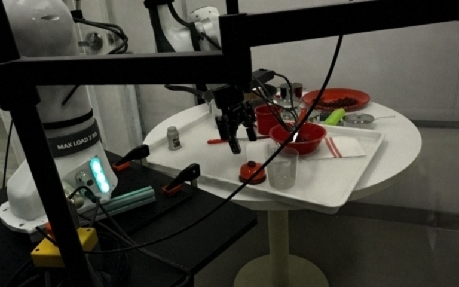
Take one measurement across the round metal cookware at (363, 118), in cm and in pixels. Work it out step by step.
Actual size: about 9.5 cm
Opposite edges: (344, 118), (374, 118)
Apparent size = 374 - 344 = 30 px
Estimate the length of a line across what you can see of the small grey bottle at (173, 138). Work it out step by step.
Actual size: about 7.7 cm
Opposite edges: (172, 126), (175, 150)
Apparent size = sqrt((175 - 172)^2 + (150 - 126)^2) = 24 px
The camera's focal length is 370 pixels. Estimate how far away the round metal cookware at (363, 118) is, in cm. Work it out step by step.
Depth = focal length * actual size / apparent size = 370 * 9.5 / 30 = 117.2 cm
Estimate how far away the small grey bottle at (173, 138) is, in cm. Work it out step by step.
Depth = focal length * actual size / apparent size = 370 * 7.7 / 24 = 118.7 cm
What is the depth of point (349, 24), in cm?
31.2
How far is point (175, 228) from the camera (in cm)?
69.4
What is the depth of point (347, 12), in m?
0.308
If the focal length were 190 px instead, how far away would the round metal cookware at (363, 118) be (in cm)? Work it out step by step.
Depth = focal length * actual size / apparent size = 190 * 9.5 / 30 = 60.2 cm
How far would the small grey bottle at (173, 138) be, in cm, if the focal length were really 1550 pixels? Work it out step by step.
Depth = focal length * actual size / apparent size = 1550 * 7.7 / 24 = 497.3 cm
